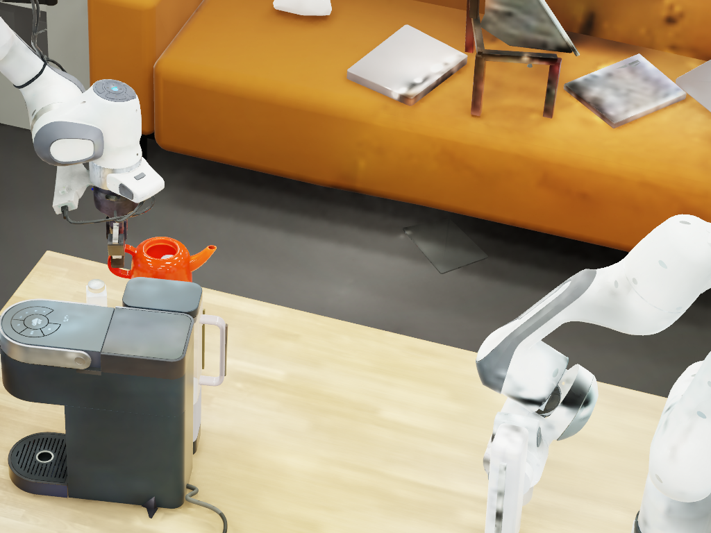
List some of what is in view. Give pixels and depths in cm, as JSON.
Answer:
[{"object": "water tank lid", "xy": [156, 288], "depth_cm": 288.2}, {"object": "flat grey slab", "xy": [625, 96], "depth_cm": 458.7}, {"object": "black coffee machine", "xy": [93, 348], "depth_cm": 275.3}, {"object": "flat silver slab", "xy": [387, 65], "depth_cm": 462.5}, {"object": "chair", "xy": [543, 26], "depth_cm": 445.6}]

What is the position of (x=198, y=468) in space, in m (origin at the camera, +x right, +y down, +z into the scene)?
(-0.257, 0.330, 3.005)

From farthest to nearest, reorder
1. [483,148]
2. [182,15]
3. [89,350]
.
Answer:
[182,15], [483,148], [89,350]

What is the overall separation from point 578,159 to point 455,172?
0.313 metres

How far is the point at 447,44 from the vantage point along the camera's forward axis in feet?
15.654

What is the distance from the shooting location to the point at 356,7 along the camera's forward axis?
4903 millimetres

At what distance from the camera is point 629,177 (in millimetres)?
4396

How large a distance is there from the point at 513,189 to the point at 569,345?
0.407 metres

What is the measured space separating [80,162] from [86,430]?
0.452 meters

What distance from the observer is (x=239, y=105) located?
4.610 m

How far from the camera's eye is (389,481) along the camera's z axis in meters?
3.007

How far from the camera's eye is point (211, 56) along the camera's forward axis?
15.283ft

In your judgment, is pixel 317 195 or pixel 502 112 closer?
pixel 502 112

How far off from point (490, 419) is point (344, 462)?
0.279m

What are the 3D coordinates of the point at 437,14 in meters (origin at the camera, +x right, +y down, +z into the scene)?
(0.218, -0.674, 4.897)

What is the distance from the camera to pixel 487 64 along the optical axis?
4704 millimetres

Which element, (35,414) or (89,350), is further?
(35,414)

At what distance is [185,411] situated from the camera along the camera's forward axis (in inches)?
111.05
